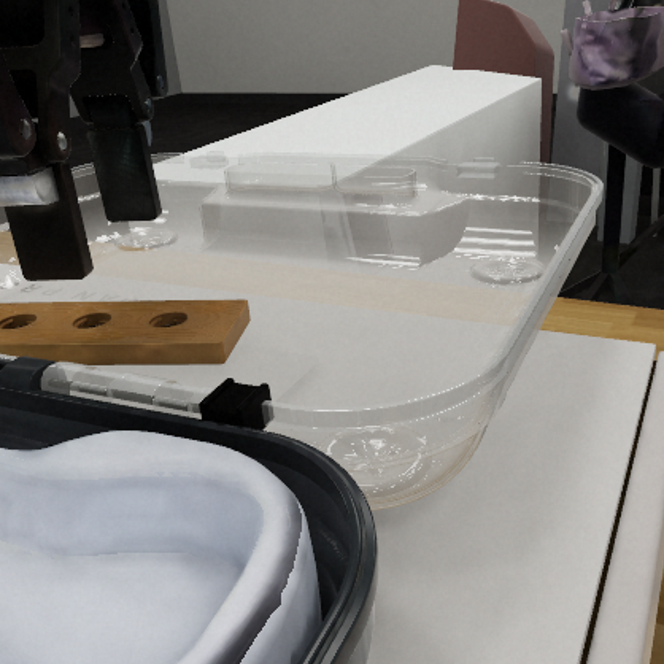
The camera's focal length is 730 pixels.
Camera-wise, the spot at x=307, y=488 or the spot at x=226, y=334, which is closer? Comparing the spot at x=307, y=488 with the spot at x=226, y=334, the nearer to the camera is the spot at x=307, y=488.
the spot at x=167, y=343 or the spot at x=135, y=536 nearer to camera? Comparing how far the spot at x=167, y=343 and the spot at x=135, y=536 are from the camera, the nearer is the spot at x=135, y=536.
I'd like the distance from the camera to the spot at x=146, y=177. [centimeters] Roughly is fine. The distance from the camera to the spot at x=146, y=177 comes out to 30cm.
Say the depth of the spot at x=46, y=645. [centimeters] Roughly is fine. Seen from the camera, the spot at x=46, y=645 lies at a depth of 12cm.
